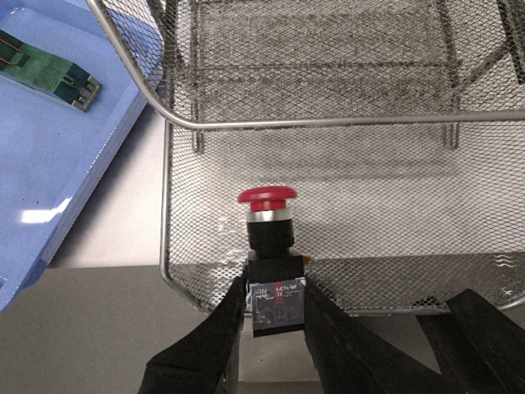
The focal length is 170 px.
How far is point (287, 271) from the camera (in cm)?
9.2
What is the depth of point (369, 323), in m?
0.881
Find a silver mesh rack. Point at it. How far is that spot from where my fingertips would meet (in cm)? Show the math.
Where the fingertips would meet: pixel (274, 285), depth ≈ 11.0 cm
Silver mesh rack: pixel (509, 16), depth ≈ 13.1 cm
Forward = object depth - fingertip depth = 13.1 - 11.0 = 2.1 cm
Right of the fingertips ≈ 18.4 cm
Down from the fingertips ≈ -19.8 cm
Distance = √(forward² + right² + down²) = √(2.1² + 18.4² + (-19.8)²) = 27.1 cm
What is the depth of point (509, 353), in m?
0.094
